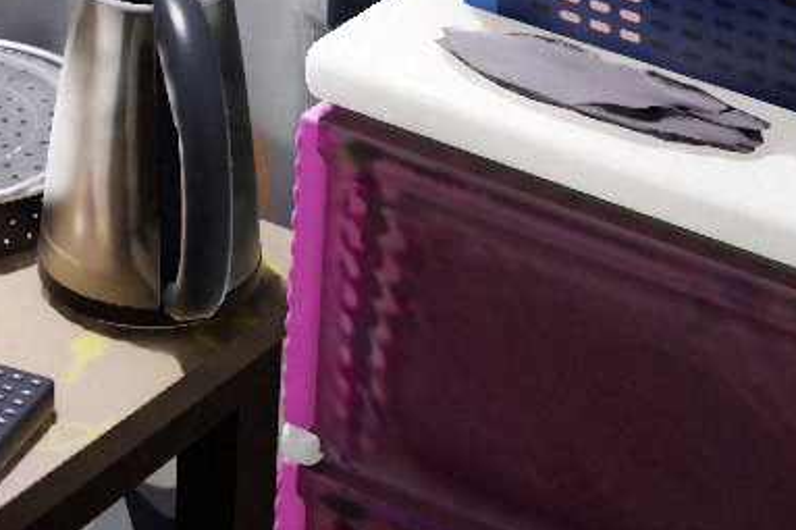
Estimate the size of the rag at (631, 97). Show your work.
Physical size ≈ 16.9 cm
Edge pixels: (443, 35), (764, 142)
Apparent size = √((764 − 443)² + (142 − 35)²) = 338 px
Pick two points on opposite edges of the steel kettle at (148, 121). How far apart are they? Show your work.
Physical size ≈ 12.5 cm
Edge pixels: (54, 121), (251, 121)
Apparent size = 251 − 54 = 197 px
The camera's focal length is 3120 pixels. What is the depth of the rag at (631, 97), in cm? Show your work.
Distance from the camera = focal length × physical size / apparent size = 3120 × 16.9 / 338 = 156.0 cm
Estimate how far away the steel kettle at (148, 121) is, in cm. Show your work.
Distance from the camera = focal length × physical size / apparent size = 3120 × 12.5 / 197 = 198.0 cm
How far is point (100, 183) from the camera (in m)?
1.950
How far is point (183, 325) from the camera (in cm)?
199.2
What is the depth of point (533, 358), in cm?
153.7
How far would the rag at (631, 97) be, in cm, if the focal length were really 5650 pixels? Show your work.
Distance from the camera = focal length × physical size / apparent size = 5650 × 16.9 / 338 = 282.5 cm
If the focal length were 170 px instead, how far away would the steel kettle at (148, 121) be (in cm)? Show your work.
Distance from the camera = focal length × physical size / apparent size = 170 × 12.5 / 197 = 10.8 cm
